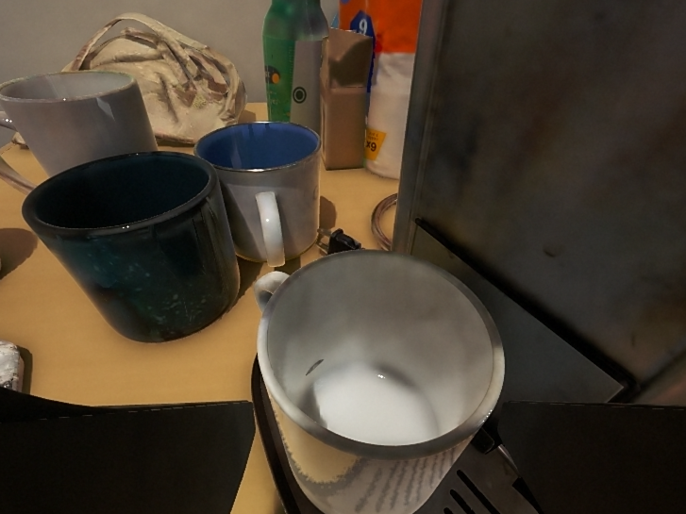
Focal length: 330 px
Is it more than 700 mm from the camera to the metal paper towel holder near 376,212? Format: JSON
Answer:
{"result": false}
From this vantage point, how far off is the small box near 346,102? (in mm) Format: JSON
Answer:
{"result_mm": 374}
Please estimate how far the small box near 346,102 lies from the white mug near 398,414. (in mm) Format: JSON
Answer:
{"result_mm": 329}
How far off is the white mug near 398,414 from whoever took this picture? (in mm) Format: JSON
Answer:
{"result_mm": 163}
